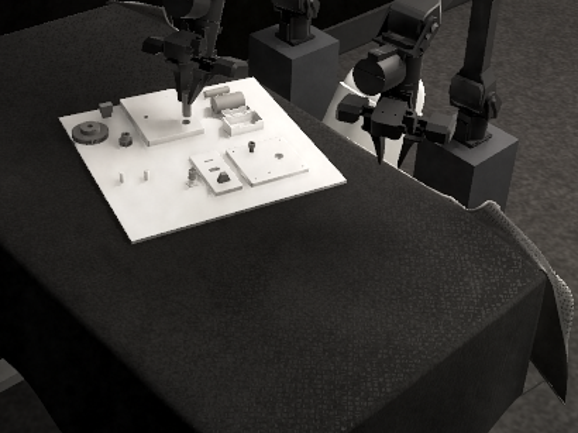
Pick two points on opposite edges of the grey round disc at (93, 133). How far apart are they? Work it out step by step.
True span ≈ 6.1 cm
Opposite edges: (72, 133), (108, 133)
Span in pixels = 108 - 72 = 36 px
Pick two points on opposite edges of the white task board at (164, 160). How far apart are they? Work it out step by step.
True span ≈ 37.8 cm
Opposite edges: (94, 181), (294, 124)
Span in pixels = √((294 - 94)² + (181 - 124)²) = 208 px
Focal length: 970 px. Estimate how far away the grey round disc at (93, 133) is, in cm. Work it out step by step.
Distance from the camera = focal length × true span / span in pixels = 970 × 6.1 / 36 = 164.4 cm
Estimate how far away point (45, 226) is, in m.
1.522
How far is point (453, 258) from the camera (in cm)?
156.9
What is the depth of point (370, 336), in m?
1.404
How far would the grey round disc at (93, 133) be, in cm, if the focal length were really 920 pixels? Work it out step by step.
Distance from the camera = focal length × true span / span in pixels = 920 × 6.1 / 36 = 155.9 cm
